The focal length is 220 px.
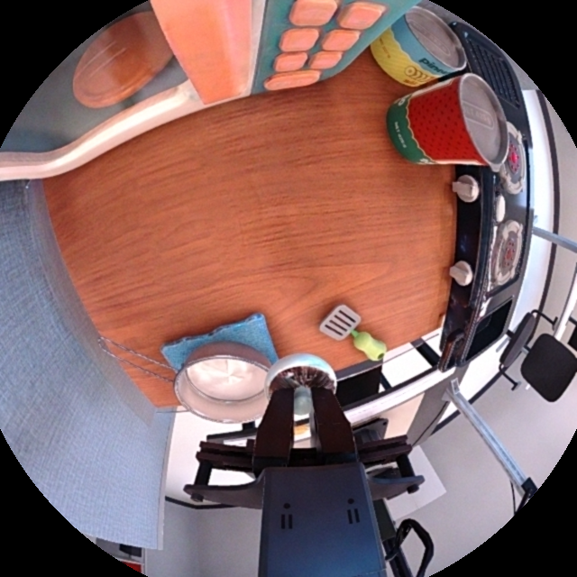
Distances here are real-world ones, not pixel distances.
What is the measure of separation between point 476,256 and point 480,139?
0.415 ft

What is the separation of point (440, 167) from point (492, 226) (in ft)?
0.258

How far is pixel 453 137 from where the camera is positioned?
0.086m

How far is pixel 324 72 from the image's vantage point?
3.69 inches

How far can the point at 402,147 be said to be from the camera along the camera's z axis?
0.137m

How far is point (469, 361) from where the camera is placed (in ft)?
0.771

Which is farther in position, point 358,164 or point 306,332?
point 306,332

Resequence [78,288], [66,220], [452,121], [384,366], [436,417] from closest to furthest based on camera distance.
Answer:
[452,121]
[66,220]
[78,288]
[436,417]
[384,366]

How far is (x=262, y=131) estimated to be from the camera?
0.419ft

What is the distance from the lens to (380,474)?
0.746 feet

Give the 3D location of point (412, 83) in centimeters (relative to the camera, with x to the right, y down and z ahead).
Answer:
(11.0, -18.2, 11.2)

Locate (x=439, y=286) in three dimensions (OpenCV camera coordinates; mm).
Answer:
(177, -3, 217)

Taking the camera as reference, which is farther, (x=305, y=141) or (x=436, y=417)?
(x=436, y=417)

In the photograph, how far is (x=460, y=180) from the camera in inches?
5.91

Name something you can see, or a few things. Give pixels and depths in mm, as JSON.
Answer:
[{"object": "tomato tin", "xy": [479, 132], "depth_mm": 78}, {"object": "silver metal pan", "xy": [220, 370], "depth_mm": 194}, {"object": "blue cloth", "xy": [181, 348], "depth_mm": 177}]

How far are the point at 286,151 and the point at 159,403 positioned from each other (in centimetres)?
30.0

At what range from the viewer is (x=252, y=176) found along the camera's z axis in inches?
5.55

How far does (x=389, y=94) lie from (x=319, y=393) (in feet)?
0.770
